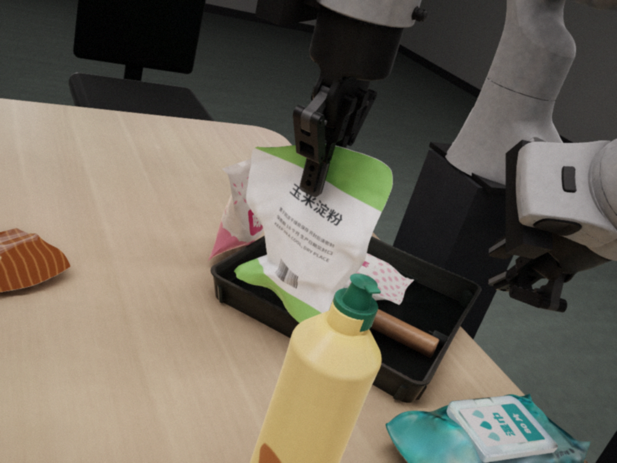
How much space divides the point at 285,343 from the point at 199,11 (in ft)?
5.87

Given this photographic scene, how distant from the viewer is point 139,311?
0.70 metres

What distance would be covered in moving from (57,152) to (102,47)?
4.297 ft

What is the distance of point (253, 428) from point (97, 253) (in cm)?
31.8

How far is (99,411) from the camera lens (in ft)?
1.83

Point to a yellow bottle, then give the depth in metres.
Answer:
[295, 421], 0.411 metres

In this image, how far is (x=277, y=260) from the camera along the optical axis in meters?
0.67

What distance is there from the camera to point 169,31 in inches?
87.23

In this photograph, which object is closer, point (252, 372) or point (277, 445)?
point (277, 445)

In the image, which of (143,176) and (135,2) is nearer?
(143,176)

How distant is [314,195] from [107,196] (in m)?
0.41

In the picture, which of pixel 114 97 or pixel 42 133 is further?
pixel 114 97

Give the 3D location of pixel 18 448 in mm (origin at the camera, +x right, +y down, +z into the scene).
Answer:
(-231, 173, 504)

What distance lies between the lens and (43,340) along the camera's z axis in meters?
0.62

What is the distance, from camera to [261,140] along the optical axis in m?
1.28

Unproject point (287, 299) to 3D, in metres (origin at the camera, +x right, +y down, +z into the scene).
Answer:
(-0.022, 0.072, 0.661)

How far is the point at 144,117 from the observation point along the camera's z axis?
3.993 ft

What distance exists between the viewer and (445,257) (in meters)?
1.02

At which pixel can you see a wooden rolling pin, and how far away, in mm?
(382, 325), 762 mm
